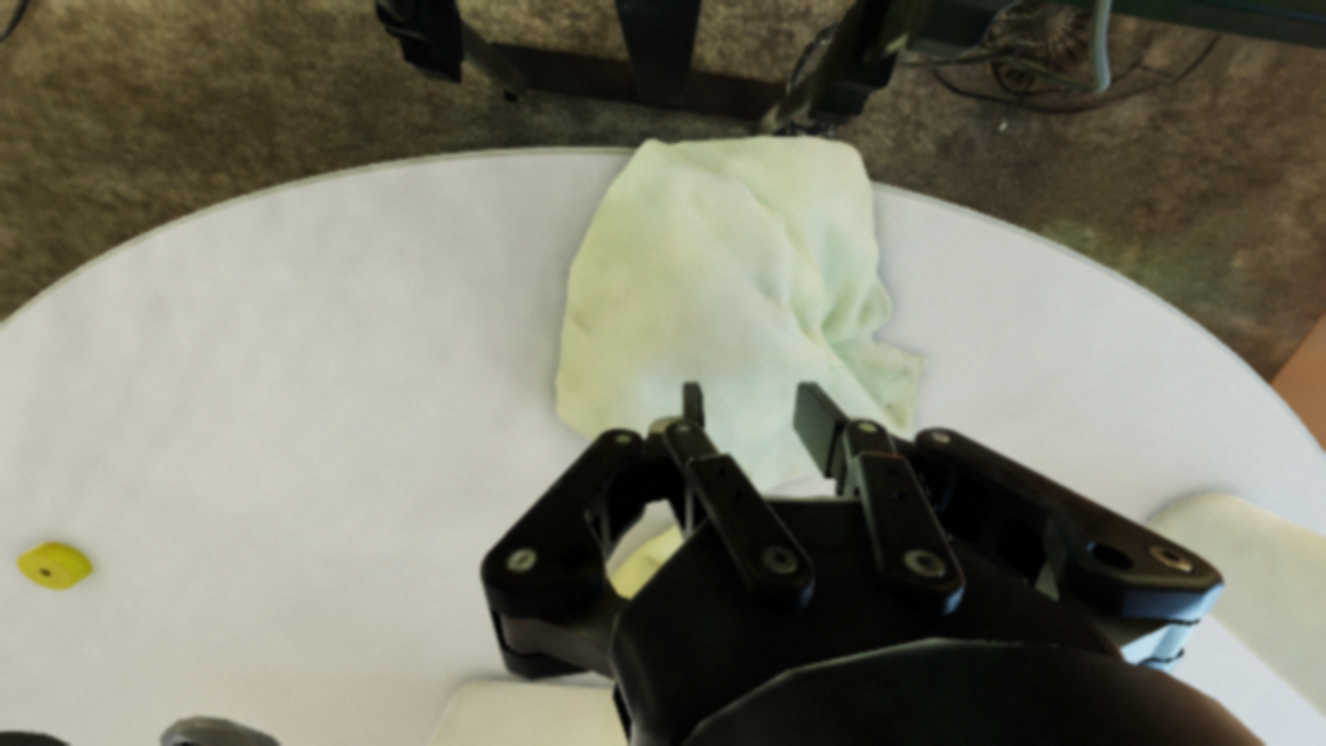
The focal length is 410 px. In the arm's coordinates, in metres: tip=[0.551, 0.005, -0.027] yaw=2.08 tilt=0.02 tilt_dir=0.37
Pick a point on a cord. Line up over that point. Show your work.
Cord: pixel (1099, 23)
Going straight down, the gripper lands at: (740, 383)
Offset right in the image ≈ 0.125 m
Offset up in the image ≈ 0.136 m
Image right, in the arm's axes = (cos(yaw), sin(yaw)) = (cos(2.08), sin(2.08)) = (-0.487, 0.873)
Image up, in the arm's axes = (-sin(yaw), cos(yaw)) = (-0.873, -0.487)
Move = offset right × image right + offset up × image up = 0.125 × (-0.487, 0.873) + 0.136 × (-0.873, -0.487) = (-0.180, 0.043) m
New position = tip + move = (0.551, 0.005) + (-0.180, 0.043) = (0.371, 0.048) m
Distance to move = √((-0.180)² + 0.043²) = 0.185 m
Lined up already (within 0.02 m)? 0.185 ≥ 0.02, so no
